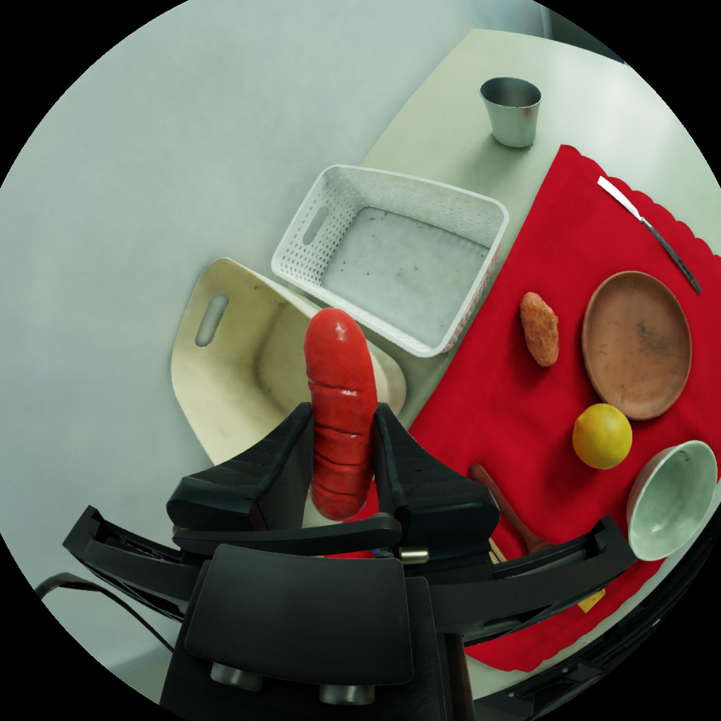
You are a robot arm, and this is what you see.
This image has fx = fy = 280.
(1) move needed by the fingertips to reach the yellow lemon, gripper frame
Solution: 20.1cm to the right, 5.5cm down, 2.6cm forward.
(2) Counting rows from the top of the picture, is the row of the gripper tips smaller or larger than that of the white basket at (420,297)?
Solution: Larger.
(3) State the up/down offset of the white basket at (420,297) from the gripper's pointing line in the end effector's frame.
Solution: 2.0cm up.
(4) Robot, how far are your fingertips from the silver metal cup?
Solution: 35.3cm.
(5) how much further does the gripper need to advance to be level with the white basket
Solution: 20.0cm.
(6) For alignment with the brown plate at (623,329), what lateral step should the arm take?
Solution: 27.1cm to the right.
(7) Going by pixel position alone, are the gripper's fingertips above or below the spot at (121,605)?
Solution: Above.
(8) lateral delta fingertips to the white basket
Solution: 7.4cm to the right.
